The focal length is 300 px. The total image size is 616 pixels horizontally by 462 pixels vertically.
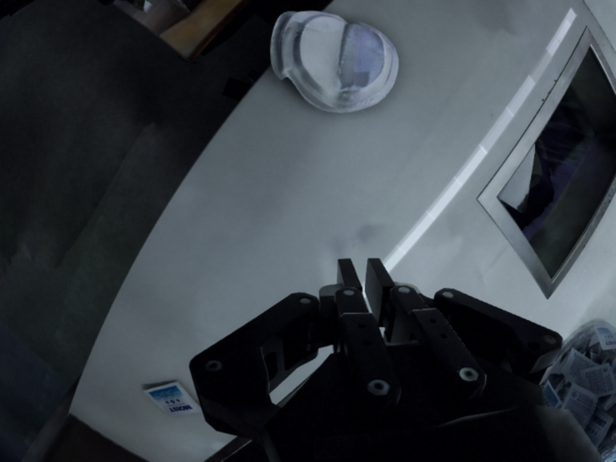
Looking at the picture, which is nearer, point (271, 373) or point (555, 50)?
point (271, 373)

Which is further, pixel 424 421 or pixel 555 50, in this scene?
pixel 555 50

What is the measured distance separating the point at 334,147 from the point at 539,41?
25.1 cm

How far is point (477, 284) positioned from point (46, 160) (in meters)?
1.550

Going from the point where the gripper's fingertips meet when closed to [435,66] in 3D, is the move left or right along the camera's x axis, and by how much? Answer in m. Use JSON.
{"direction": "right", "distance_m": 0.077}

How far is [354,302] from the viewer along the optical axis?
11.4 centimetres

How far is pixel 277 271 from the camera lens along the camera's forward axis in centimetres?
24.9

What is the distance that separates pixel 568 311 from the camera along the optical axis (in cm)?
29.7

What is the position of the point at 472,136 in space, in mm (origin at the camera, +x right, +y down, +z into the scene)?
(142, -81, 226)

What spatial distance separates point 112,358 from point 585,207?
60.4cm

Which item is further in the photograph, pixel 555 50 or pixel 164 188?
pixel 164 188

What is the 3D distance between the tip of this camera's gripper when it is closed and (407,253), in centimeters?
10.1

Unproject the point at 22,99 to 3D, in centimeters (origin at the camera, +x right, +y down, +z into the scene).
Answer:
(-132.9, -61.1, 87.0)

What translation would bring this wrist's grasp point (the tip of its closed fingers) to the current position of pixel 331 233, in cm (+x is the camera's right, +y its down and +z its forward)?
(-0.9, -2.3, 7.4)

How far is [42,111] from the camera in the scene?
0.905 meters

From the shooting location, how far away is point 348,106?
20.3cm

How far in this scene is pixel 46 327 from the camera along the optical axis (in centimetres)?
119.9

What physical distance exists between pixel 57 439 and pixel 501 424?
50.6cm

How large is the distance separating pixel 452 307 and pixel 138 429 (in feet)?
1.378

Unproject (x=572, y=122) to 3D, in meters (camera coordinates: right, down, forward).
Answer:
(0.497, -0.204, 0.391)

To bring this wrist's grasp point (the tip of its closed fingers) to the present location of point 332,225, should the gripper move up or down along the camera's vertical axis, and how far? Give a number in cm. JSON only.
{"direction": "up", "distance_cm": 2.9}

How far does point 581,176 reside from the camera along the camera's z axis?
12.03 inches

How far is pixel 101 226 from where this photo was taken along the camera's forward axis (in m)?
1.074

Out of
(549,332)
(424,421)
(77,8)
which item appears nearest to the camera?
(424,421)

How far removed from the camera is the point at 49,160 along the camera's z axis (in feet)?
3.185

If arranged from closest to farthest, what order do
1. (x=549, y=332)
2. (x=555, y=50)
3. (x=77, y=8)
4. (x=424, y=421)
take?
(x=424, y=421), (x=549, y=332), (x=555, y=50), (x=77, y=8)

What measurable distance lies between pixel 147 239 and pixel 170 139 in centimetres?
92.3
